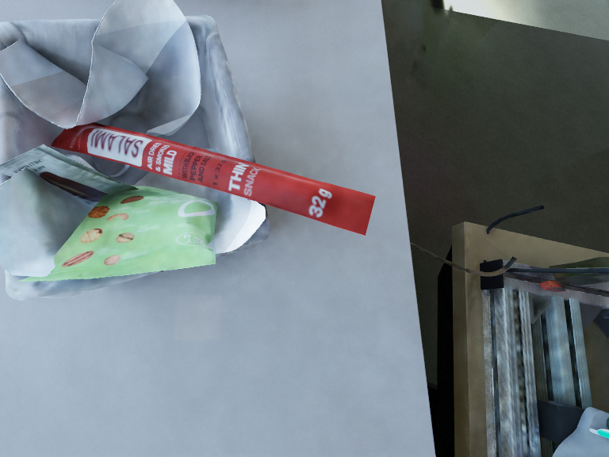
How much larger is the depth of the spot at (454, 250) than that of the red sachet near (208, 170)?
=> ~269 mm
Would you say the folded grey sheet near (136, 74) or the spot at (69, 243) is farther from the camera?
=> the folded grey sheet near (136, 74)
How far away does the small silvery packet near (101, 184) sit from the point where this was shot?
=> ~191 mm
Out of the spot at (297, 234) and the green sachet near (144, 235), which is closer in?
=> the green sachet near (144, 235)
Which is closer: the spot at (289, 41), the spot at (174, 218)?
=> the spot at (174, 218)
